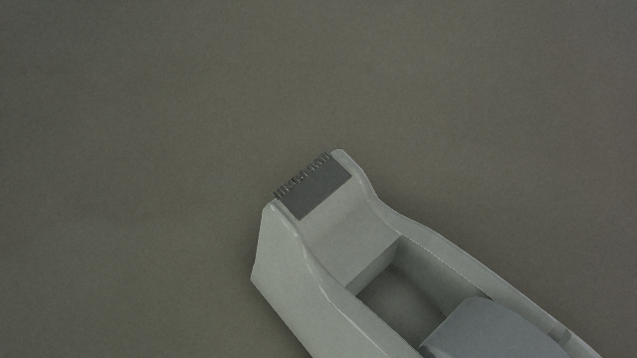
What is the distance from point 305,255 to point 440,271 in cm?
3.9

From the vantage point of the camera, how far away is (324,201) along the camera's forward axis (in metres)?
0.158

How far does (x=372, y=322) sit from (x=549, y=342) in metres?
0.043

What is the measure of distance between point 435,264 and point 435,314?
2.9cm

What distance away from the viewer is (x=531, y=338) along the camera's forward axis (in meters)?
0.124

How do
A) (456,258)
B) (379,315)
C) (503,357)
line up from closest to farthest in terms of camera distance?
(503,357)
(456,258)
(379,315)

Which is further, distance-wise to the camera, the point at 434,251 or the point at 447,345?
the point at 434,251

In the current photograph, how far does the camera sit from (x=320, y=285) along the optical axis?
158 millimetres

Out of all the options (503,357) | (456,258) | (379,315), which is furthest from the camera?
(379,315)

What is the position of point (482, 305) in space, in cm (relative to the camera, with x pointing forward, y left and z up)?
(13.5, -4.0, -3.1)

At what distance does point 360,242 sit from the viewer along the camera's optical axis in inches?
6.46

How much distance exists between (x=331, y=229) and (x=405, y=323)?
1.63 inches

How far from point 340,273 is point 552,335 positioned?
0.058 meters

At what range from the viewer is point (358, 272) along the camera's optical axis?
158mm

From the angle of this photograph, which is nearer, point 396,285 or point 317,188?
point 317,188

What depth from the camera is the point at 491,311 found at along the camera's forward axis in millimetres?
132

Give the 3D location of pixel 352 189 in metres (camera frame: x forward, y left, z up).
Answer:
(0.161, -0.010, -0.003)

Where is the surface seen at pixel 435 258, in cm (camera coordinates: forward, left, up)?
(15.4, -3.2, -2.2)

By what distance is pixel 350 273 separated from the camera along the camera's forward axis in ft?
0.521

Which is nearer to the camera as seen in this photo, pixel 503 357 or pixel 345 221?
pixel 503 357

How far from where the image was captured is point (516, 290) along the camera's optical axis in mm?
144

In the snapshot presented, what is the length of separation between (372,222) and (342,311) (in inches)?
1.17

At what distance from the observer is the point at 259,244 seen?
0.174 metres
